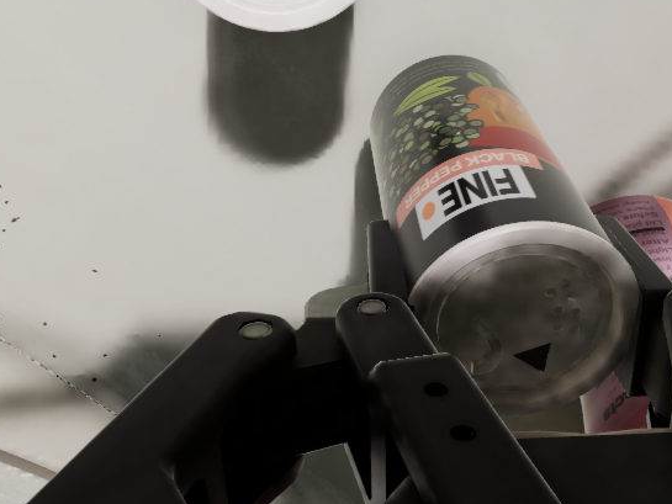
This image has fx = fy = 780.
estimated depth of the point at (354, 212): 26.6 cm
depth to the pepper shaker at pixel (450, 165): 14.9 cm
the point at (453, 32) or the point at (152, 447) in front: The point at (152, 447)
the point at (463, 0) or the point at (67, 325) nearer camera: The point at (463, 0)
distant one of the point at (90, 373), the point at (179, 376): The point at (90, 373)
